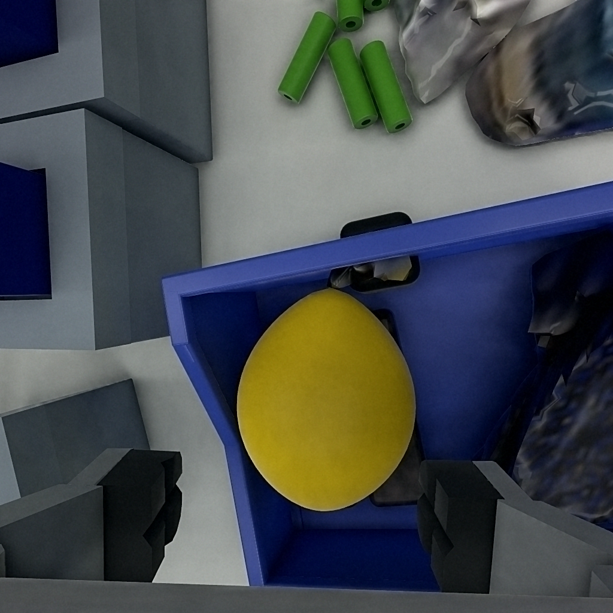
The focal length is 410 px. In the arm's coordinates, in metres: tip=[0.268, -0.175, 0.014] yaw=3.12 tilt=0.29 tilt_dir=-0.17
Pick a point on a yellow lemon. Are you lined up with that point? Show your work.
Yellow lemon: pixel (358, 414)
Going straight down, the gripper lands at: (339, 424)
Offset right in the picture: about 0.005 m
Offset up in the picture: about 0.002 m
Picture right, in the arm's axes = (cos(yaw), sin(yaw)) = (cos(3.12), sin(3.12)) = (-1.000, 0.022)
Picture up, in the arm's axes = (-sin(yaw), cos(yaw)) = (-0.022, -1.000)
Move = offset right * picture right + offset up * picture up = 0.005 * (-1.000, 0.022) + 0.002 * (-0.022, -1.000) = (-0.005, -0.002) m
Goal = tip + move = (0.268, -0.175) + (-0.005, -0.002) = (0.263, -0.177) m
Length of the move = sqrt((-0.005)^2 + (-0.002)^2) = 0.005 m
Lined up (within 0.02 m)? 0.005 < 0.02, so yes
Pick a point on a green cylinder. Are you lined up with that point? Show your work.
Green cylinder: pixel (357, 91)
Going straight down, the gripper lands at: (339, 424)
Offset right in the picture: about -0.013 m, ignoring height (the point only appears right of the landing spot because of the viewpoint)
Offset up in the picture: about 0.134 m
Picture right, in the arm's axes = (cos(yaw), sin(yaw)) = (cos(3.12), sin(3.12)) = (-1.000, 0.022)
Picture up, in the arm's axes = (-sin(yaw), cos(yaw)) = (-0.022, -1.000)
Move = offset right * picture right + offset up * picture up = -0.013 * (-1.000, 0.022) + 0.134 * (-0.022, -1.000) = (0.010, -0.134) m
Goal = tip + move = (0.268, -0.175) + (0.010, -0.134) = (0.278, -0.309) m
Length of the move = sqrt(0.010^2 + (-0.134)^2) = 0.134 m
Lined up (within 0.02 m)? 0.134 >= 0.02, so no
